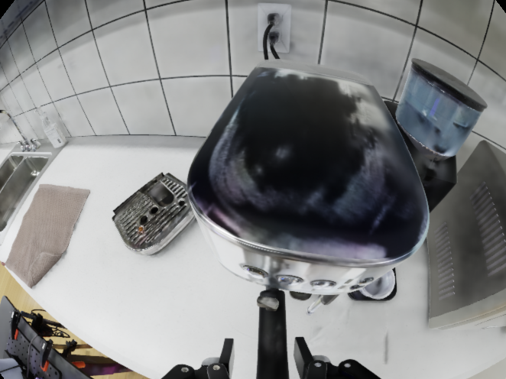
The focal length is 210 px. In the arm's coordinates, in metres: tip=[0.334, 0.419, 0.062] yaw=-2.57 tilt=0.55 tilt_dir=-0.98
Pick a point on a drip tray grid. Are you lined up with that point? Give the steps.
Drip tray grid: pixel (147, 213)
Going straight down, the gripper lands at: (263, 345)
Error right in the picture ≈ -0.236 m
Error up in the picture ≈ 0.230 m
Picture right, in the arm's axes = (cos(yaw), sin(yaw)) = (cos(-2.57), sin(-2.57)) = (-0.841, -0.541)
Picture up, in the arm's axes = (-sin(yaw), cos(yaw)) = (0.541, -0.841)
Move = error right · picture right + error up · picture up = -0.236 · (-0.841, -0.541) + 0.230 · (0.541, -0.841) = (0.323, -0.066) m
New position = tip + move = (0.334, 0.419) + (0.323, -0.066) = (0.657, 0.353) m
Length of the move = √(0.323² + (-0.066)²) = 0.330 m
Lined up (within 0.02 m)? 0.330 ≥ 0.02, so no
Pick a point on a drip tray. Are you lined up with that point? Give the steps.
Drip tray: pixel (163, 244)
Going straight down, the gripper lands at: (263, 345)
Error right in the picture ≈ -0.189 m
Error up in the picture ≈ 0.168 m
Picture right, in the arm's axes = (cos(yaw), sin(yaw)) = (cos(-2.57), sin(-2.57)) = (-0.841, -0.541)
Picture up, in the arm's axes = (-sin(yaw), cos(yaw)) = (0.541, -0.841)
Move = error right · picture right + error up · picture up = -0.189 · (-0.841, -0.541) + 0.168 · (0.541, -0.841) = (0.250, -0.039) m
New position = tip + move = (0.334, 0.419) + (0.250, -0.039) = (0.584, 0.380) m
Length of the move = √(0.250² + (-0.039)²) = 0.253 m
Lined up (within 0.02 m)? 0.253 ≥ 0.02, so no
